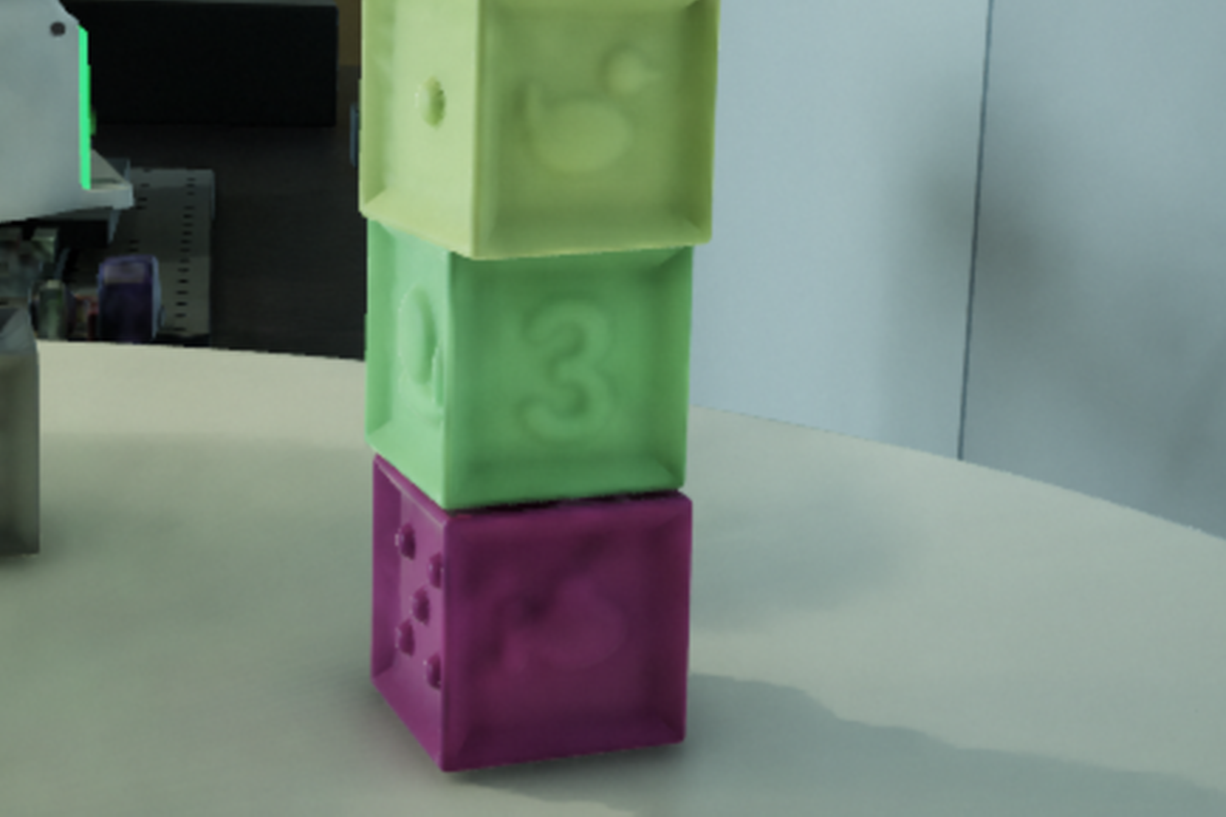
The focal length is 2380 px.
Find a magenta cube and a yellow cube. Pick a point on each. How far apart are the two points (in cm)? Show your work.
Magenta cube: at (569, 654), depth ≈ 48.9 cm
Yellow cube: at (583, 142), depth ≈ 45.9 cm
Offset in the image plane ≈ 10.4 cm
Depth offset = 48.9 - 45.9 = 3.0 cm
Distance = √(offset in the image plane² + depth offset²) = √(10.4² + 3.0²) = 10.8 cm
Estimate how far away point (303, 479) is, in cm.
69.0
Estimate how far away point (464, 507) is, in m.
0.477
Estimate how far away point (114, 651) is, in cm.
54.4
